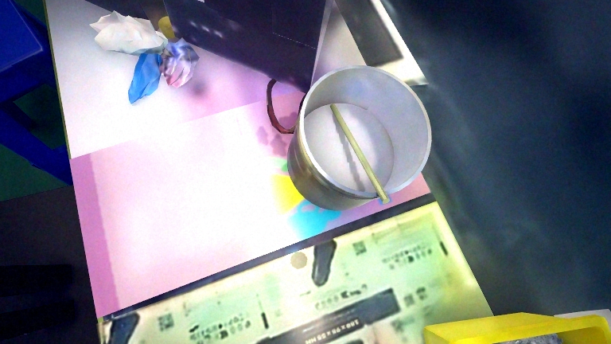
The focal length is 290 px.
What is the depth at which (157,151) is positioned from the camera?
347mm

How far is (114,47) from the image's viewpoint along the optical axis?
372 millimetres

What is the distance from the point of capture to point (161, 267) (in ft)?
1.017

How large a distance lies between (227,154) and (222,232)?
9.4 centimetres

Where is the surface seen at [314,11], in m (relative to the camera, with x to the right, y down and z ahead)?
(0.009, -0.149, 0.270)

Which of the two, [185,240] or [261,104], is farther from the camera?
[261,104]

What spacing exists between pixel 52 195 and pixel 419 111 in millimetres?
1031

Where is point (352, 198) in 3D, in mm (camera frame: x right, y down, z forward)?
(44, 25, 271)

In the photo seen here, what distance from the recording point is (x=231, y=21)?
0.324 meters

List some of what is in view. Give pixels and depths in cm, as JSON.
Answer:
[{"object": "green stick", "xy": [337, 115], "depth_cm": 32.8}, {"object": "pink rectangular sheet", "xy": [208, 195], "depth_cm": 33.6}, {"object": "crumpled white wad", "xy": [109, 29], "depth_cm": 35.2}]

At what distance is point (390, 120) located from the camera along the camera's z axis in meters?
0.335

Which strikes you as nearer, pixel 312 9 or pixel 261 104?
pixel 312 9

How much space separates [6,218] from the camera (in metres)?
0.822

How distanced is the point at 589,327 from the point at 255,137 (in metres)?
0.379

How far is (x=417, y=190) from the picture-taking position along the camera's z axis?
1.169ft

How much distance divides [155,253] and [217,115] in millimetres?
175

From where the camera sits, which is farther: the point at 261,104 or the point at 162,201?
the point at 261,104

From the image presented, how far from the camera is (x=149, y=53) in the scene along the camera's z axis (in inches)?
14.87
